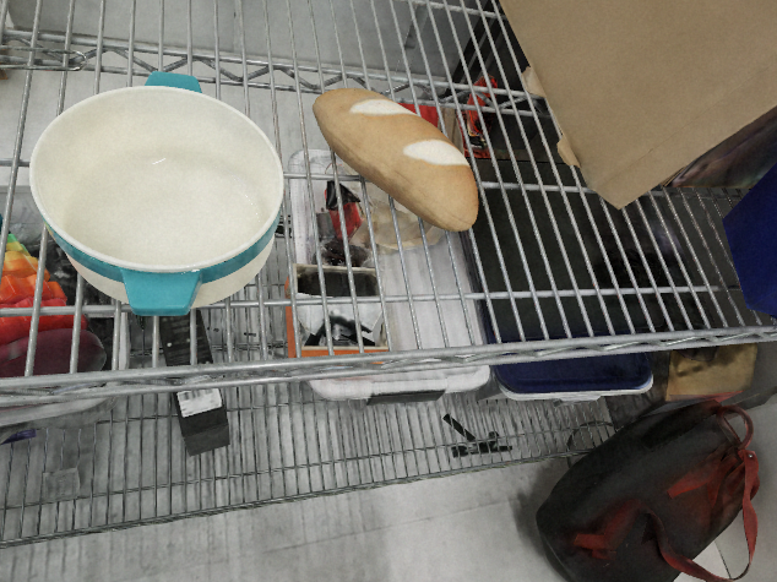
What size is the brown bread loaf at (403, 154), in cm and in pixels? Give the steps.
Real span ≈ 13.9 cm
Opposite edges: (321, 94), (477, 208)
Span in the image = √((477 − 321)² + (208 − 94)²) = 193 px
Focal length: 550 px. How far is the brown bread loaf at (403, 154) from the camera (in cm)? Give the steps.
Distance = focal length × real span ÷ span in the image = 550 × 13.9 ÷ 193 = 39.6 cm
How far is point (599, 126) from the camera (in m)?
0.486
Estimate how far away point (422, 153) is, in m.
0.371
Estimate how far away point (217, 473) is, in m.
0.953
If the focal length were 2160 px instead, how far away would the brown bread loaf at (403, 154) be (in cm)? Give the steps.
Distance = focal length × real span ÷ span in the image = 2160 × 13.9 ÷ 193 = 155.6 cm
